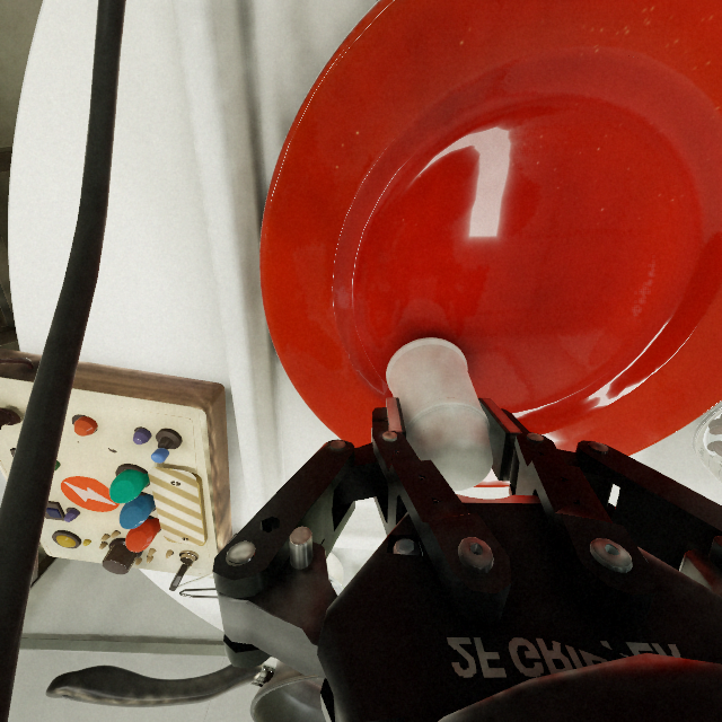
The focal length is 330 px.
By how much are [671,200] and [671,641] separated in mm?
180

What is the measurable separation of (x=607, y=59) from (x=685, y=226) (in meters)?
0.087

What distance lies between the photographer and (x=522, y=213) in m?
0.156

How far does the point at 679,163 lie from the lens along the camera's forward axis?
0.474ft

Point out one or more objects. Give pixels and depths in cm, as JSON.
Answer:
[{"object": "small shaker bottle", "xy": [436, 368], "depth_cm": 15.5}]

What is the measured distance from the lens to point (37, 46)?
0.140m

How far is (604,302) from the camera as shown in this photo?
0.580 ft

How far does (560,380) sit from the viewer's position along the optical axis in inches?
8.00

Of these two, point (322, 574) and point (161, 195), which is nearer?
point (322, 574)

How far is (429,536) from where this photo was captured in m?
0.070

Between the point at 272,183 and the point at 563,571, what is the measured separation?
6.17 inches

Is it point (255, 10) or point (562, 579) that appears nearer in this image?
point (562, 579)

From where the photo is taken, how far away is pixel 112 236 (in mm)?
178

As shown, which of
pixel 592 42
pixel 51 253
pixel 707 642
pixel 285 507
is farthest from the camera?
pixel 51 253

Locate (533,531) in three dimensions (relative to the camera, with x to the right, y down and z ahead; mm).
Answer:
(42, 42, 80)

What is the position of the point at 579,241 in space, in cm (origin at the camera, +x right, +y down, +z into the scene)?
(10.7, -5.8, 16.2)

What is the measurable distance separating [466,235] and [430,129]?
4.8 cm

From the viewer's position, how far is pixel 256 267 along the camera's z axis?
0.171 meters
